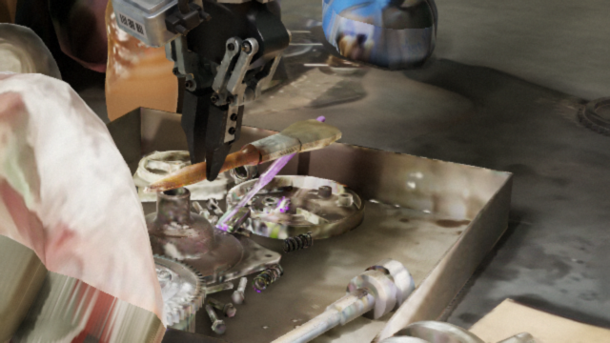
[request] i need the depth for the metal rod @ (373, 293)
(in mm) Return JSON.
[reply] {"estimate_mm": 1008}
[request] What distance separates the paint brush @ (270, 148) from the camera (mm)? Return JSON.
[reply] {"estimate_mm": 991}
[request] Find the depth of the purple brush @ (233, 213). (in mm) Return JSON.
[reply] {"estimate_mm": 1142}
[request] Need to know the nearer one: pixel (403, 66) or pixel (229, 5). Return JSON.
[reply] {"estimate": "pixel (229, 5)"}
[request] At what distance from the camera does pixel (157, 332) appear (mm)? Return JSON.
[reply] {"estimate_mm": 720}
